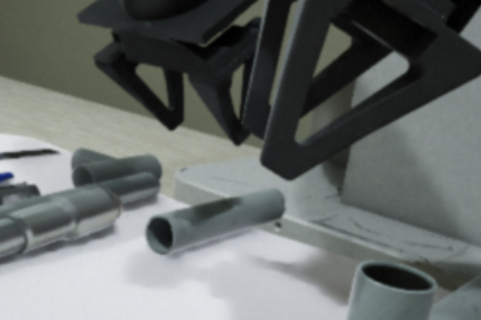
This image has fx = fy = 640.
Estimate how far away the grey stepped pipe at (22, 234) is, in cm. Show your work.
Physical span ≈ 2.6 cm
Opposite edges: (15, 211), (27, 251)
Apparent span = √((27 − 15)² + (251 − 211)²) = 42 px
Distance from the camera = focal length × physical span / apparent span = 640 × 2.6 / 42 = 39.6 cm
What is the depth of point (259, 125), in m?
0.293
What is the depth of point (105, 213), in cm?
43.6
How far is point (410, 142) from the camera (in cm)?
62.6
